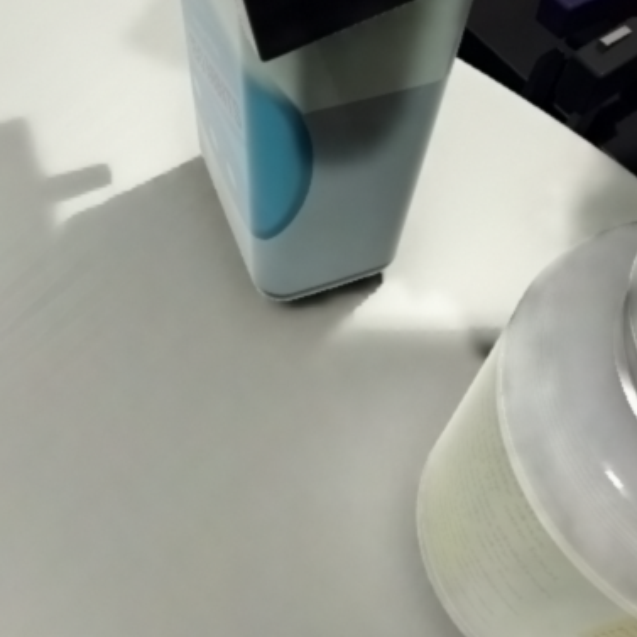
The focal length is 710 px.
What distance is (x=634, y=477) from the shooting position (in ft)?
0.26

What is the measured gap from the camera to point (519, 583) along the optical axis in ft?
0.34

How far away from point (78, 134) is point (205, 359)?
7.9cm

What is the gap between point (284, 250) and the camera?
0.481 feet

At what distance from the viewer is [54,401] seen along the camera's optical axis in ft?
0.52

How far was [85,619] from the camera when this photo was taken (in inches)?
5.48

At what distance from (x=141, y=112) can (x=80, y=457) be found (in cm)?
9.9

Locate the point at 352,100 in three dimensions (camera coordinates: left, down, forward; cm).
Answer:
(-0.6, -3.6, 11.4)

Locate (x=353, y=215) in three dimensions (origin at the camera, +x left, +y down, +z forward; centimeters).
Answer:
(-0.7, -2.1, 14.4)

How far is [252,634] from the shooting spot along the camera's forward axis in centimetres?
14.0

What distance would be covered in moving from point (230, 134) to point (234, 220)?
32mm

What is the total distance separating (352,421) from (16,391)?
0.07 metres

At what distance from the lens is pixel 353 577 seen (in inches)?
5.73

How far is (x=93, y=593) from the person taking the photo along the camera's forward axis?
5.56 inches

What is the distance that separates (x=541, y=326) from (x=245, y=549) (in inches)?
3.30

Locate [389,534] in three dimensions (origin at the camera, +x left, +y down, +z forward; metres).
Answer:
(-0.014, 0.043, 0.150)

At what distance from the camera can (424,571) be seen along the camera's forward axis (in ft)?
0.48
